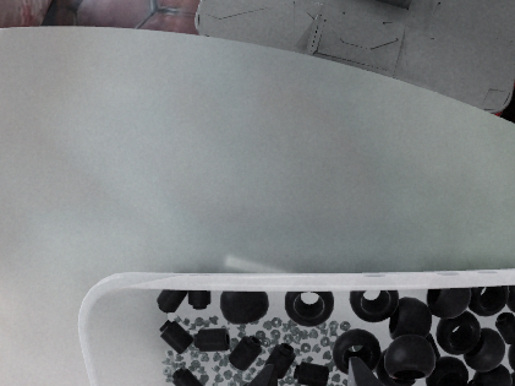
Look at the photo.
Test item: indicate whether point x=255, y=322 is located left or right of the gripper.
left
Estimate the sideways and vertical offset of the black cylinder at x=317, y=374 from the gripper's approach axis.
0.2cm to the right, then 1.7cm down
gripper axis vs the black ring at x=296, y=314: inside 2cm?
yes
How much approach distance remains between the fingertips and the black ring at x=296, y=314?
2.5cm
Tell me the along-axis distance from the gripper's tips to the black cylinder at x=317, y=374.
2.0cm
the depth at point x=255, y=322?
13.5cm
